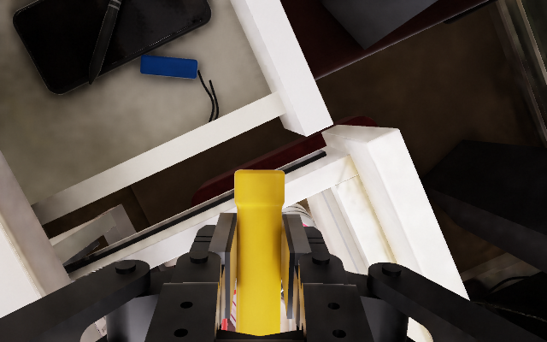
What left-right shift would put the TCP in line with the blue usb stick at column 159, row 62? Answer in cm.
8.6 to the left
What left-right shift would put the TCP in line with the black pen at column 110, row 20? Answer in cm.
12.3 to the left
How far should the end effector advance along its axis to be level with the black pen at column 110, row 20? Answer in cm. Number only.
22.7
How far is the blue usb stick at column 159, row 62 from the tool's pointing line, up or down, in the wrist camera image? Answer in cm.
6.6 up
Project the fingertip-to-blue usb stick at column 159, row 62 vector onto the approach axis: how long is it? Answer in cm. Number only.
23.1
in the cam frame, jaws up or down toward the black pen at column 110, row 20
up
